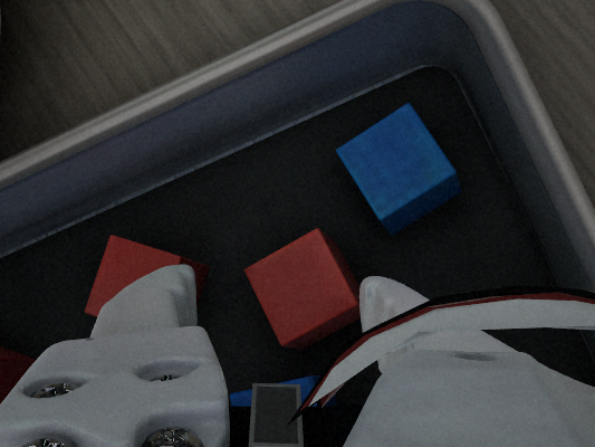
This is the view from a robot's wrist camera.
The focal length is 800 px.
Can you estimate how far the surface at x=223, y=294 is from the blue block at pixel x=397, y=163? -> 5.6 cm.
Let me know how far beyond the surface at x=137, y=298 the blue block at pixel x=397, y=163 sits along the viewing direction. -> 4.9 cm.
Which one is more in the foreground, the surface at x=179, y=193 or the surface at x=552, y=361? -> The surface at x=552, y=361.
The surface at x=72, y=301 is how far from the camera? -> 21.0 cm.
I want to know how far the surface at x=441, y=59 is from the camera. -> 19.5 cm.
